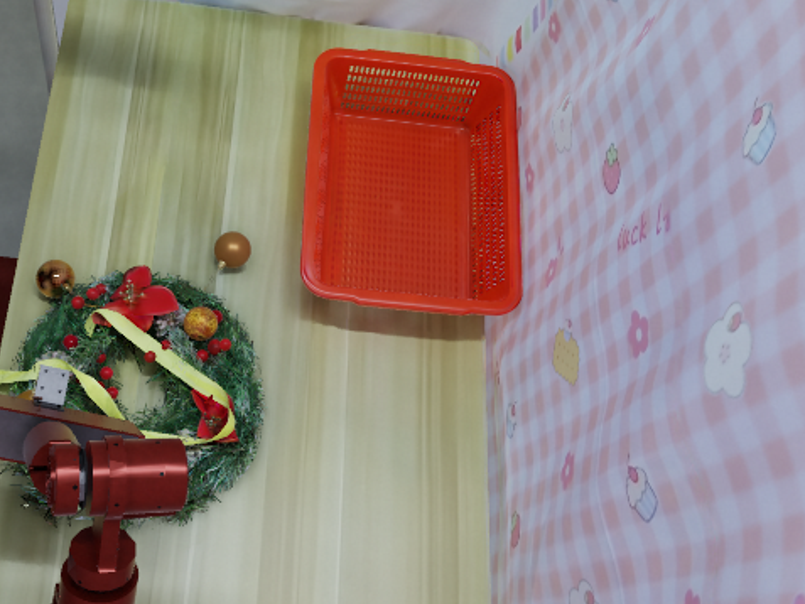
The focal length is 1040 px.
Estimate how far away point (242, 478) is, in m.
1.216
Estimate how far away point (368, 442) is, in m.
1.251
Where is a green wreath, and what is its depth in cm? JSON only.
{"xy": [64, 321], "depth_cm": 124.3}
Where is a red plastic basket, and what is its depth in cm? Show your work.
Pixel: (383, 242)
Edge pixels: (305, 176), (519, 188)
Span in pixels = √((519 - 305)² + (188 - 176)²) = 214 px
Actual span ≈ 27.2 cm
Depth = focal length × actual span / span in pixels = 1040 × 27.2 / 214 = 132.2 cm
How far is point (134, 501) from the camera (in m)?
0.745
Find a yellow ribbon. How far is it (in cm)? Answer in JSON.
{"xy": [206, 385], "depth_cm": 118.7}
